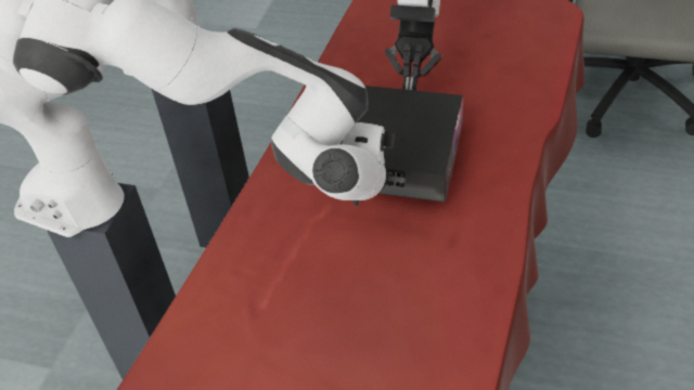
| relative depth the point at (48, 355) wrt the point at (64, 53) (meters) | 1.2 |
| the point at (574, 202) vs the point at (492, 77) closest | point at (492, 77) |
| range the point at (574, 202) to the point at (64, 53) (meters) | 1.9 |
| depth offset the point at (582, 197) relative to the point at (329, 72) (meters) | 1.4 |
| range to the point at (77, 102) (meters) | 3.1 |
